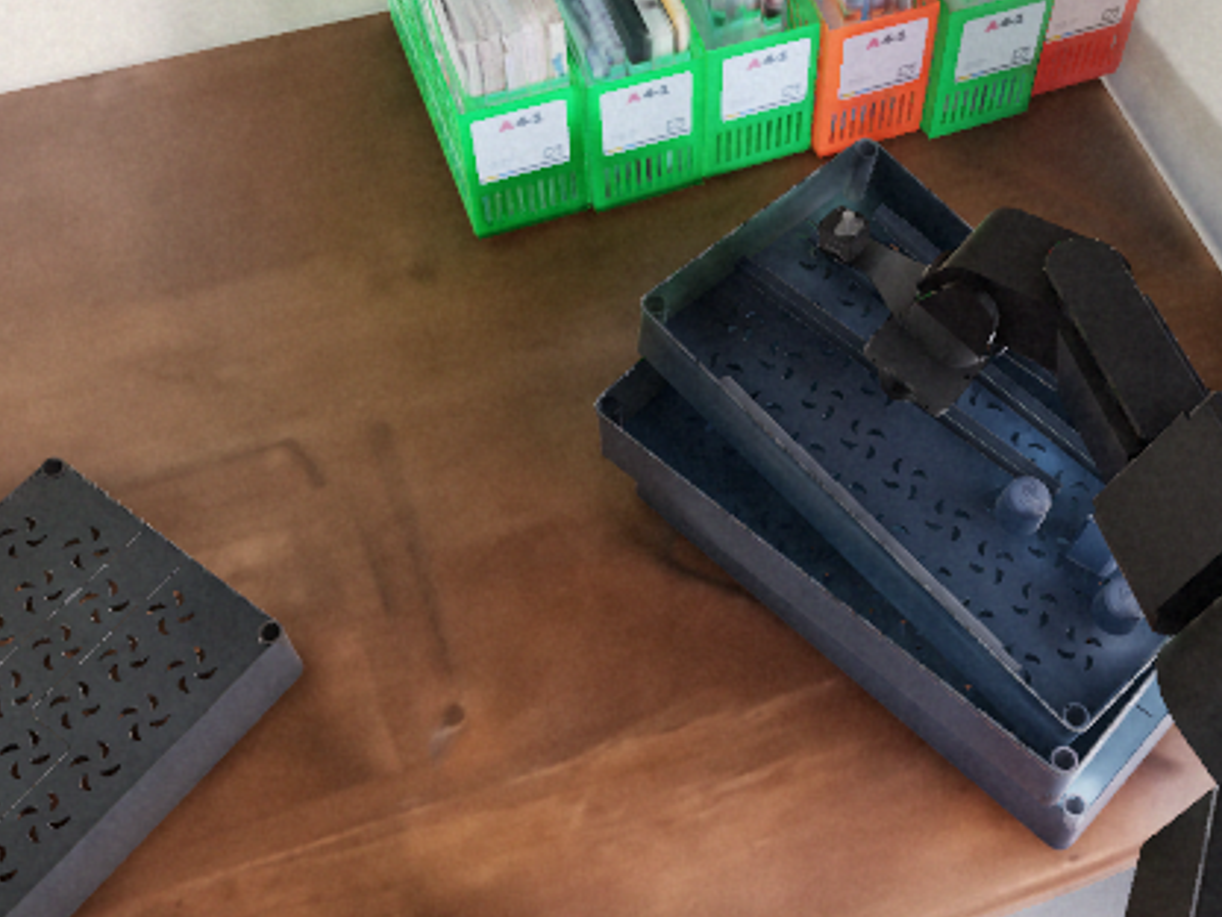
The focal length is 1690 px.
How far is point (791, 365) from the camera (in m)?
1.170
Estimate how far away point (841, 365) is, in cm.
117.6
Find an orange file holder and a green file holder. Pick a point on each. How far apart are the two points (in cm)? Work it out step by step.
Orange file holder: pixel (885, 60), depth ≈ 134.9 cm
Green file holder: pixel (677, 92), depth ≈ 129.3 cm
Difference in the image plane ≈ 16.7 cm
Depth difference = 134.9 − 129.3 = 5.6 cm
Straight-line distance = √(difference in the image plane² + depth difference²) = √(16.7² + 5.6²) = 17.6 cm
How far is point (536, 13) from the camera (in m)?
1.230
